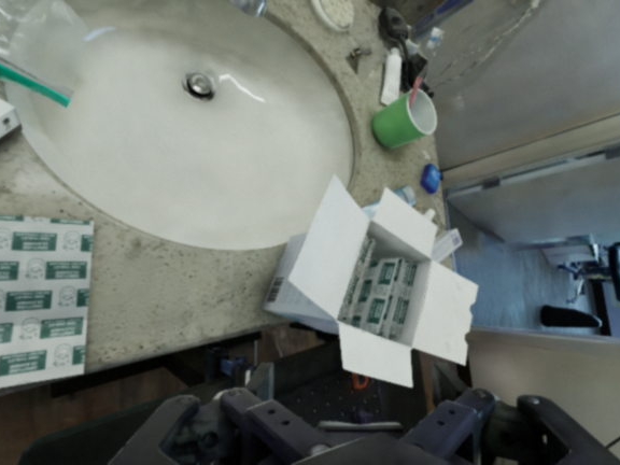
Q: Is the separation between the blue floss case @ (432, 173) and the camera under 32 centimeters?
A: No.
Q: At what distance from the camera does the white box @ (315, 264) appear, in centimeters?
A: 24.4 centimeters.
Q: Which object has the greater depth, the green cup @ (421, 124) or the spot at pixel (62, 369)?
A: The green cup @ (421, 124).
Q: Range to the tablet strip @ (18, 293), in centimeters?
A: 28.5 centimeters.
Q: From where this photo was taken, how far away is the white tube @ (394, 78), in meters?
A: 0.576 meters.
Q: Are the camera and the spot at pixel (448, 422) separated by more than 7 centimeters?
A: Yes.
